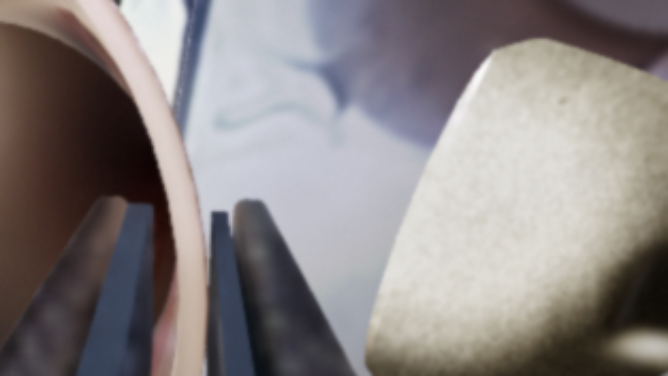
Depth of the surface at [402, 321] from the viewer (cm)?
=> I'd estimate 16.4 cm.
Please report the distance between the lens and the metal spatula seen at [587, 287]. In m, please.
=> I'd say 0.192 m.
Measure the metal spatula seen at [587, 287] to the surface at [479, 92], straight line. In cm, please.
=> About 6.9 cm apart.
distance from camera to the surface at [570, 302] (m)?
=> Depth: 0.190 m.
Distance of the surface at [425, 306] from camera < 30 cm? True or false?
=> True.
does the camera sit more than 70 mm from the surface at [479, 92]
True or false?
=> True.
